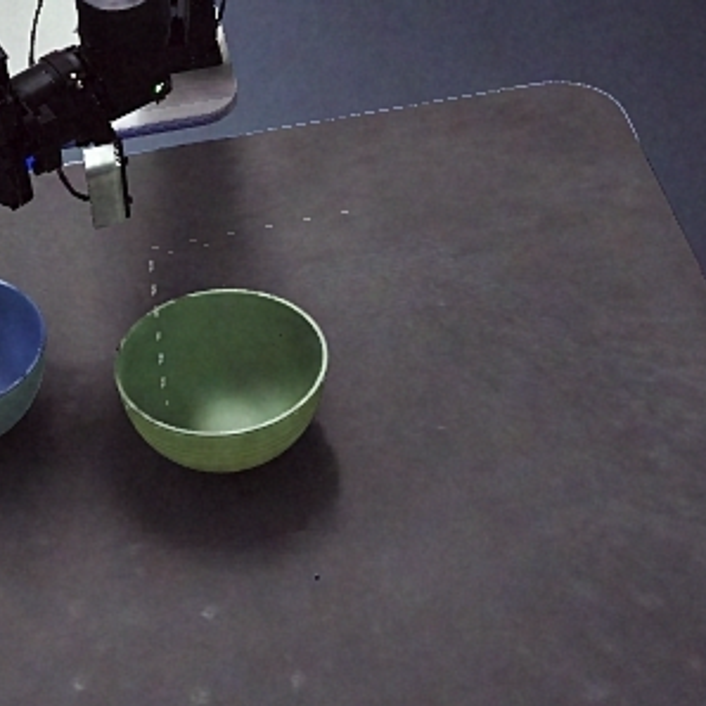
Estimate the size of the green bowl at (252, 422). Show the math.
True size ≈ 14.5 cm
Opposite edges: (114, 381), (326, 381)
Size in pixels = 326 − 114 = 212 px
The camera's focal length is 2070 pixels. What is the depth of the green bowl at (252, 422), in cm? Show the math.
Distance from the camera = focal length × true size / size in pixels = 2070 × 14.5 / 212 = 141.6 cm
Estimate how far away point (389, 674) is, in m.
1.314
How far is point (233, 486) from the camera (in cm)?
144.1
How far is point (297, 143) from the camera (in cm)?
168.8
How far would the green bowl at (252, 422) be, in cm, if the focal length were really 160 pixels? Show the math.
Distance from the camera = focal length × true size / size in pixels = 160 × 14.5 / 212 = 10.9 cm
